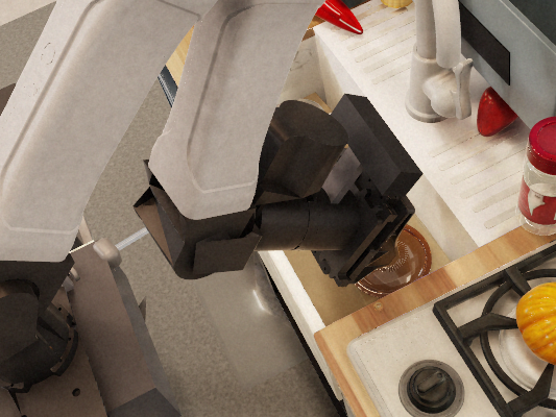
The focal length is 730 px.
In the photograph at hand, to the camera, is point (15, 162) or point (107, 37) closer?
point (107, 37)

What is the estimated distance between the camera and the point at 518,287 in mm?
573

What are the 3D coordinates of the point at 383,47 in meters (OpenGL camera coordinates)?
(0.111, 0.170, -0.774)

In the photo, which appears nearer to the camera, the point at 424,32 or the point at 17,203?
the point at 17,203

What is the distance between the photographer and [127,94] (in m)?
0.393

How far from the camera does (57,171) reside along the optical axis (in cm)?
40.3

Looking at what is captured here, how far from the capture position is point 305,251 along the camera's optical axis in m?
0.769

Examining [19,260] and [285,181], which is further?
[285,181]

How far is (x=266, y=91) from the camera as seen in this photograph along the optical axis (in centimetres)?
45.3

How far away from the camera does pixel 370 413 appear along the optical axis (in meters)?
0.572

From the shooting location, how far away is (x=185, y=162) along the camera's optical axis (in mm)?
473

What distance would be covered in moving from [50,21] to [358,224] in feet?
1.046

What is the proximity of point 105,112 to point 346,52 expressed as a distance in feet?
1.429

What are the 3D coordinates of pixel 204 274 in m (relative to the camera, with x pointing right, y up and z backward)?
(-0.054, -0.049, -0.539)

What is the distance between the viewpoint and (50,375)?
1.716 ft

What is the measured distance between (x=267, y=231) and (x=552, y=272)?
227 millimetres

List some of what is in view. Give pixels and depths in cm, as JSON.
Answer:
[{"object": "tap lever", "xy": [453, 98], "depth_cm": 65.1}, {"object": "clear container", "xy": [554, 195], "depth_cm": 57.6}, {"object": "tap spout", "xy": [441, 21], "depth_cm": 50.3}, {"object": "knob", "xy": [432, 383], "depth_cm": 54.2}]

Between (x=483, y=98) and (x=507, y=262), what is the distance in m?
0.159
